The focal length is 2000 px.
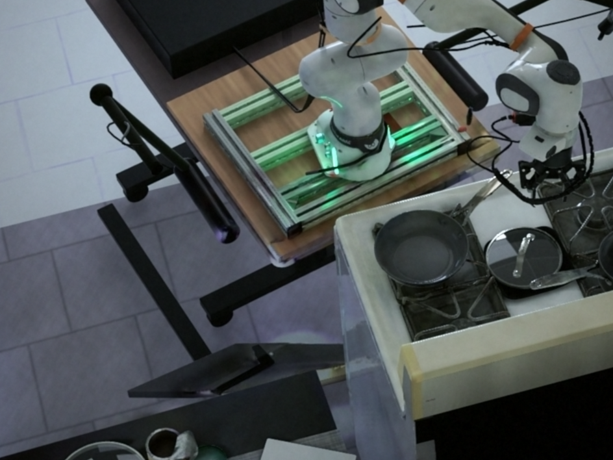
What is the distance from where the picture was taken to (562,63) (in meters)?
4.033

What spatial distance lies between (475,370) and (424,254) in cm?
48.0

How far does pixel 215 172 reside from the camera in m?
4.810

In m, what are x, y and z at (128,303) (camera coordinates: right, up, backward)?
(-0.495, -0.203, -5.573)

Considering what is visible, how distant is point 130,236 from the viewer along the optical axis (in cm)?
559.6

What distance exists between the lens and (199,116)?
4914mm

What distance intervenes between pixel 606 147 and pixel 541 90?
1.820m

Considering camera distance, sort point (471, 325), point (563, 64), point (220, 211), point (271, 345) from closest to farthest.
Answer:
point (563, 64) → point (471, 325) → point (220, 211) → point (271, 345)

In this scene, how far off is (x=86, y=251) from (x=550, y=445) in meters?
1.845

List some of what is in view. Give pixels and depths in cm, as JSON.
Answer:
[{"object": "frying pan", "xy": [401, 255], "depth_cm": 442.5}, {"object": "clear pot lid", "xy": [523, 263], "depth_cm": 440.5}, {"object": "grate", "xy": [584, 224], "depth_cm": 444.8}]

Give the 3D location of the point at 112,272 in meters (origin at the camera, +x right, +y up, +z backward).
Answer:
(-0.547, -0.120, -5.643)

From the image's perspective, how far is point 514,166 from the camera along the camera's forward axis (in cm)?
578.7

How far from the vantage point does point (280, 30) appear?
200.63 inches

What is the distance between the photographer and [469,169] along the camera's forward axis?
4.786 metres

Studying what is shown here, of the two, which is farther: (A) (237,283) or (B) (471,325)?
(A) (237,283)

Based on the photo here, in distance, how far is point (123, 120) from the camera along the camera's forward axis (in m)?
4.320

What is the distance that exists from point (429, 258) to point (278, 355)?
39.05 inches

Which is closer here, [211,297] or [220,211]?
[220,211]
